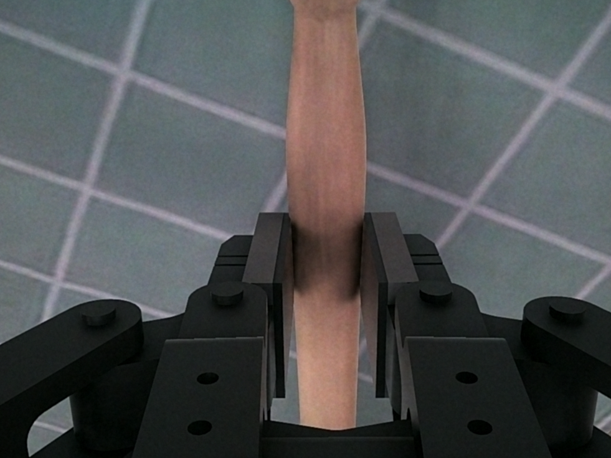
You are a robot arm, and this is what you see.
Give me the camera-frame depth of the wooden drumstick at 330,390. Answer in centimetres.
17.9 cm or so.
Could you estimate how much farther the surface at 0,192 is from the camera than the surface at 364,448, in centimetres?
Looks like 11.6 cm.
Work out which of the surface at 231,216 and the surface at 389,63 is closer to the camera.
I'd say the surface at 389,63.
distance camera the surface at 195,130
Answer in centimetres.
The depth is 18.1 cm.
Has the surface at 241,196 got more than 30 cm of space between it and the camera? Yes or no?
No.
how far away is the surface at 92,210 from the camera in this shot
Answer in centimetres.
The camera is 19.9 cm from the surface at 92,210.
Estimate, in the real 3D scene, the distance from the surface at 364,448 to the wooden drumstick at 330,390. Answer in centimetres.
That's roughly 10.0 cm.
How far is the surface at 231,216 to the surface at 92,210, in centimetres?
Roughly 3.7 cm.
